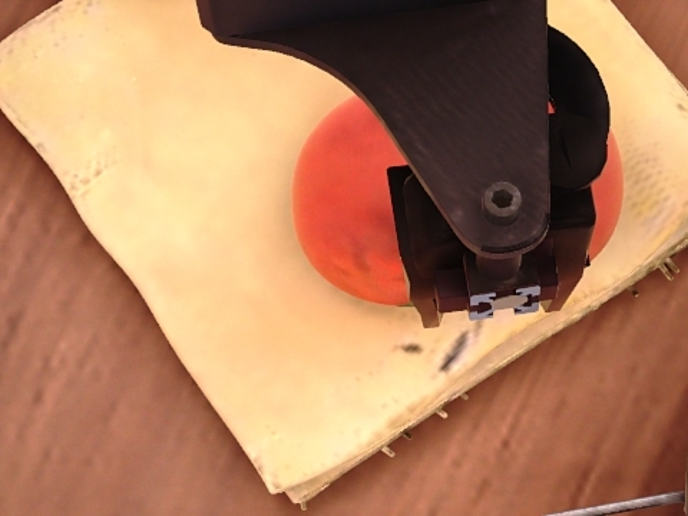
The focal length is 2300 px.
the spot at [423, 285] camera distance (centimeters): 32.4
distant one of the spot at [641, 340], the spot at [460, 232]: spot at [641, 340]
the spot at [145, 96] range from camera (centimeters): 42.8
the spot at [6, 460] depth (from camera) (centimeters): 40.9
depth to the spot at [324, 307] (centimeters): 41.0
estimated depth of the spot at [83, 453] (centimeters): 40.8
real distance the spot at [6, 460] to the spot at [641, 340] (centimeters): 11.5
